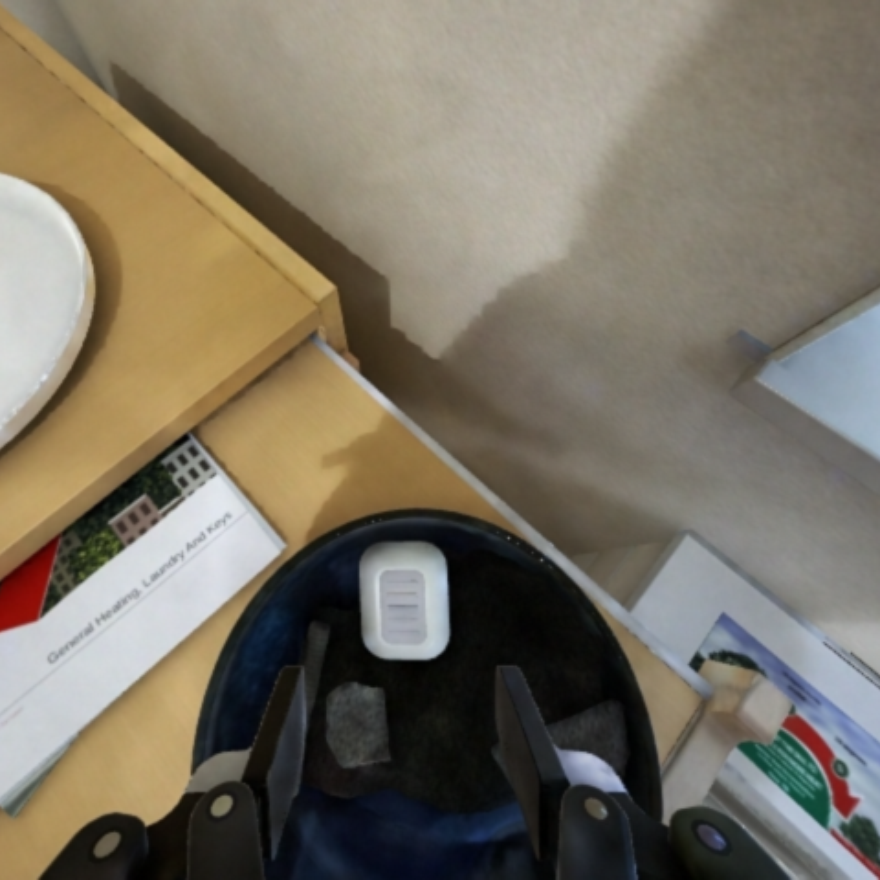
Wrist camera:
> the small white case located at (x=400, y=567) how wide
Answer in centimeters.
4.3 cm
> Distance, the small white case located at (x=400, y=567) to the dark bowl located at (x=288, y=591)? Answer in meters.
0.057 m
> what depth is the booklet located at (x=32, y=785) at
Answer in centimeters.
20.2 cm
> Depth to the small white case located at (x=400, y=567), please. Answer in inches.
7.4 in
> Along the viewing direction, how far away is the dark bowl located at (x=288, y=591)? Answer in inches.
7.5 in
